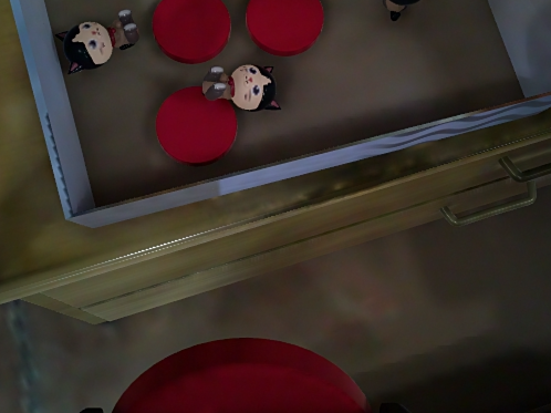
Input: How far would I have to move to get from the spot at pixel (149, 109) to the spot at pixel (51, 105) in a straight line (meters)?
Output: Straight line: 0.066 meters.
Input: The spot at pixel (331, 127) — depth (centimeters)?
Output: Maybe 39.1 centimeters.
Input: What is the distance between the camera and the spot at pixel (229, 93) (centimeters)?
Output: I'd estimate 36.9 centimeters.
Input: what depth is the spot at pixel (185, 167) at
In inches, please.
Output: Close to 15.0 inches.
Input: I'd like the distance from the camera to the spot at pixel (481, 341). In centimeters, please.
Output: It's 74.4 centimeters away.
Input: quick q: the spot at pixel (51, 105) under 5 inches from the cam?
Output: no
